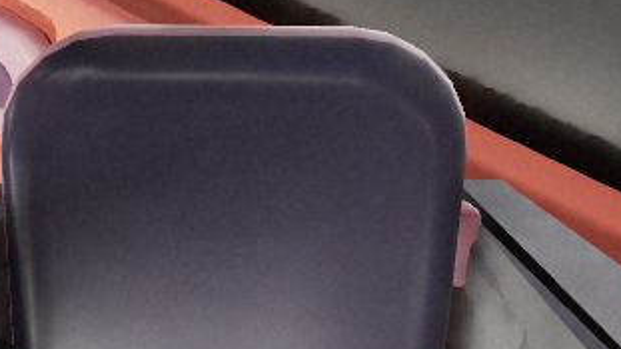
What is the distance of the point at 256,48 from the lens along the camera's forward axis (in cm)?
5.2

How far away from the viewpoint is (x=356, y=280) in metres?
0.057

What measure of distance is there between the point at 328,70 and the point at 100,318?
1.05 inches

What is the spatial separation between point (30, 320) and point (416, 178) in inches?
1.28

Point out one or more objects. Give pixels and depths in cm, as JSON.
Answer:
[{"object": "watch", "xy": [326, 238], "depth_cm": 5.6}]

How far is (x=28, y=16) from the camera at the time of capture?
212 millimetres

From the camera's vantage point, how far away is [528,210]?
6.5cm

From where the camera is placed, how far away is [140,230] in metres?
0.054

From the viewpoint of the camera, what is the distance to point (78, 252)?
0.053 m

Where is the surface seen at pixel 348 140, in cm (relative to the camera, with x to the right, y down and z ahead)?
(0.3, -0.3, 5.4)

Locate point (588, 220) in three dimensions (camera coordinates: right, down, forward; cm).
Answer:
(5.1, 0.8, 14.2)

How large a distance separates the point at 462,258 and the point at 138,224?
0.090ft

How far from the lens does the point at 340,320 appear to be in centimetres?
5.8

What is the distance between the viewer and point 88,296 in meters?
0.055
